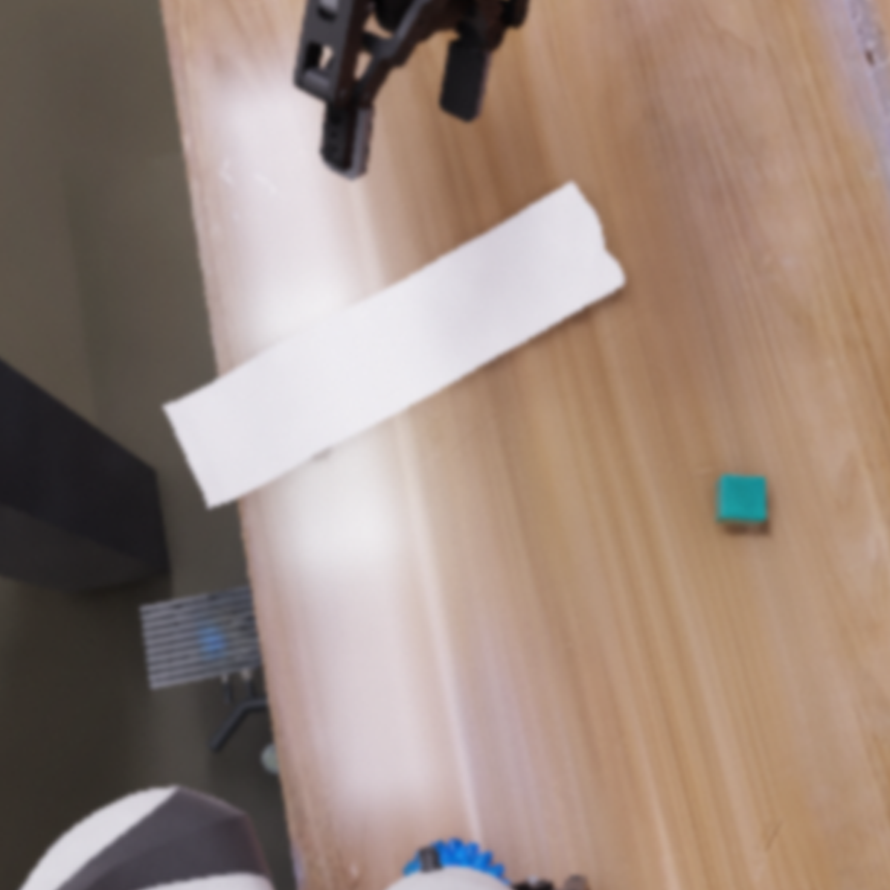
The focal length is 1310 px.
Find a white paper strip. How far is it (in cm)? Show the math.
Pixel: (350, 365)
Edge pixels: (189, 459), (601, 233)
Size in pixels = sqrt((601 - 189)^2 + (459 - 233)^2) = 470 px
True size ≈ 30.8 cm
Depth = focal length * true size / size in pixels = 1310 * 30.8 / 470 = 85.8 cm
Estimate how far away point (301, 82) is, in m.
0.57
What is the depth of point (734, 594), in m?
0.81
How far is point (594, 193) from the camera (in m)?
0.88
